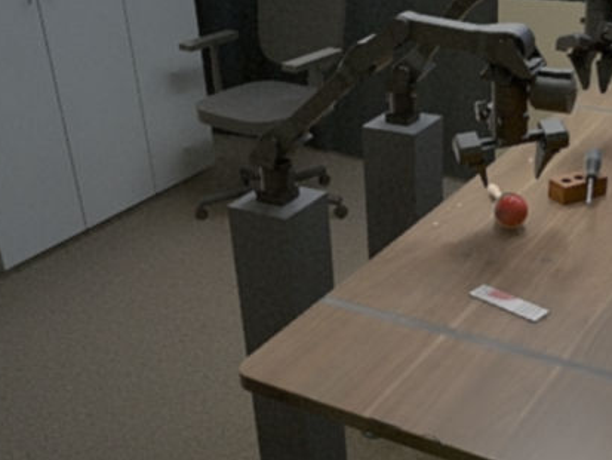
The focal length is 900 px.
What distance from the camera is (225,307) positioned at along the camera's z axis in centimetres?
315.2

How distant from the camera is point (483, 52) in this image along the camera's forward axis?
4.620 feet

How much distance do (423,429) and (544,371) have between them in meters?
0.203

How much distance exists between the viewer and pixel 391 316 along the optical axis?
1337mm

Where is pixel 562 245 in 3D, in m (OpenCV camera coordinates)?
(0.433, 0.026, 1.500)

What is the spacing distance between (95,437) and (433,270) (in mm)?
1452

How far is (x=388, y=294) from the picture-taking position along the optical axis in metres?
1.398

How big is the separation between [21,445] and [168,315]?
736 millimetres

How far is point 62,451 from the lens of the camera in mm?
2508

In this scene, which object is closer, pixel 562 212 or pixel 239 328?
pixel 562 212

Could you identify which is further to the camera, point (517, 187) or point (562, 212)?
point (517, 187)

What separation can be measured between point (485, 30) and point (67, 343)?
6.750ft

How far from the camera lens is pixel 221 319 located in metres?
3.082

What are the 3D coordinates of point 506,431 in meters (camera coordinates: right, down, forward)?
(0.243, 0.244, 1.074)

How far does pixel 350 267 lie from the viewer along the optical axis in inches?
131.77

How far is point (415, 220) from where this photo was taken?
84.30 inches
